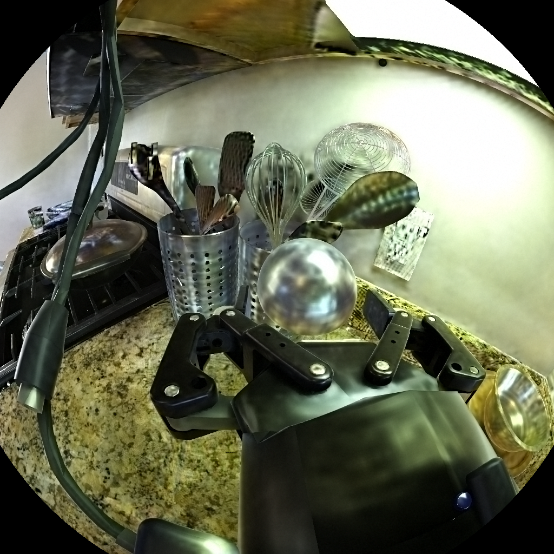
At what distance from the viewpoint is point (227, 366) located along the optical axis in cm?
31.1

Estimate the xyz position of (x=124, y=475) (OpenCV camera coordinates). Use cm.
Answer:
(-17.8, 23.0, 14.0)

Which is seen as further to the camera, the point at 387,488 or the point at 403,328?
the point at 403,328

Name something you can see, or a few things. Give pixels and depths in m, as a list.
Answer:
- small silver metal bowl [508,374]: 0.169 m
- large olive-brown spoon [383,193]: 0.190 m
- stove grate [142,295]: 0.379 m
- silver ladle [314,280]: 0.150 m
- large pan [118,258]: 0.281 m

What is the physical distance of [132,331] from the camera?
33.0 centimetres

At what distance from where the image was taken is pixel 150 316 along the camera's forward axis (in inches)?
14.51

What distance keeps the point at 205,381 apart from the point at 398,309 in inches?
4.87

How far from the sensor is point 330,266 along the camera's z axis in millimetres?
156

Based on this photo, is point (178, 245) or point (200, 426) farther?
point (178, 245)

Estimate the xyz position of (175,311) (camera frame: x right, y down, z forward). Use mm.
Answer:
(-165, 56, 333)

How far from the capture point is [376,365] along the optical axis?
73mm

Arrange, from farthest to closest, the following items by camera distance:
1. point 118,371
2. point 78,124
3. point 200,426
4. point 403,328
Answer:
point 78,124 → point 118,371 → point 403,328 → point 200,426

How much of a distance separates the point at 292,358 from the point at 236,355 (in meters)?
0.048

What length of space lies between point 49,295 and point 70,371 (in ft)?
0.705

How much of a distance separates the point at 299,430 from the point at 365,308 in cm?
13.7

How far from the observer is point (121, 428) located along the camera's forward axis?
190mm

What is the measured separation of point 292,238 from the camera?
24.1 centimetres

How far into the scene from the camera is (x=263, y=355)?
8.5 cm
